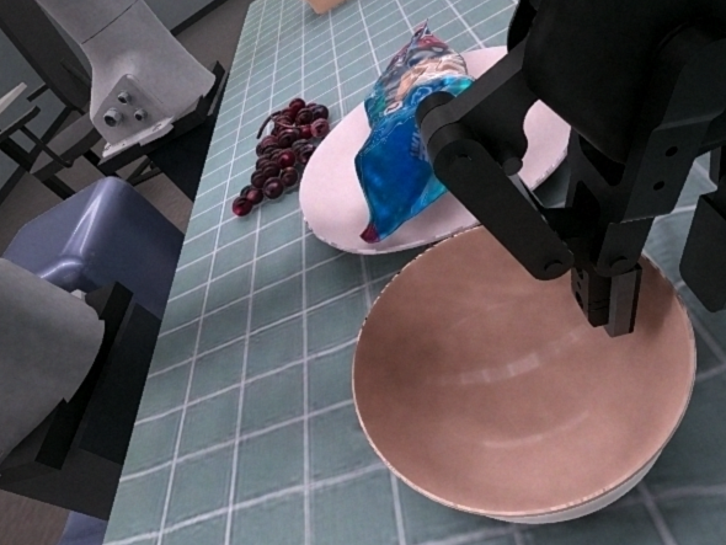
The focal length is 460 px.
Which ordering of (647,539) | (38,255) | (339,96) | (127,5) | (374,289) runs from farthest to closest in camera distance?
(127,5)
(38,255)
(339,96)
(374,289)
(647,539)

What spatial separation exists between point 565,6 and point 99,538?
35.92 inches

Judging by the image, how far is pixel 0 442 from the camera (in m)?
0.332

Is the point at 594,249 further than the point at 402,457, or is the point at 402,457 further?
the point at 402,457

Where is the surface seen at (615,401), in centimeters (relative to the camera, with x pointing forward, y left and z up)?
(17.7, -9.6, -4.9)

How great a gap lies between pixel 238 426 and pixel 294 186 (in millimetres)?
228

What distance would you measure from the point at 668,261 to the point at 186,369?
0.994 feet

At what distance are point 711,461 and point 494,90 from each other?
0.508ft

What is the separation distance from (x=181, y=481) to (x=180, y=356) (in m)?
0.102

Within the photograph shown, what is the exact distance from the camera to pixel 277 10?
34.13 inches

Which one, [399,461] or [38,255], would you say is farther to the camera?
[38,255]

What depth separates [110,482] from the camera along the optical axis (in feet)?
1.292

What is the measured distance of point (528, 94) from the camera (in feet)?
0.334

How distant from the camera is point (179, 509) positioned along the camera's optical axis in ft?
0.841

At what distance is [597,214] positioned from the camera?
139 mm

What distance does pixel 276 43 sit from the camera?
735 mm

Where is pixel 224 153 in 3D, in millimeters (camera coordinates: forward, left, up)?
(553, 168, 144)

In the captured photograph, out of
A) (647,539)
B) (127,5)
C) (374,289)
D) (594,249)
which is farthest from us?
(127,5)

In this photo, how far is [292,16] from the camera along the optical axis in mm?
790

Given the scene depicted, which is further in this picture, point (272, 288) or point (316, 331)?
point (272, 288)

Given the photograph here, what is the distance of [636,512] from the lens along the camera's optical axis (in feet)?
0.538

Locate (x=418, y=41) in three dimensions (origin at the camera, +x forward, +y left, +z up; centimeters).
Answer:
(36.1, -4.3, 18.0)

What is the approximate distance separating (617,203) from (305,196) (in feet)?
0.847
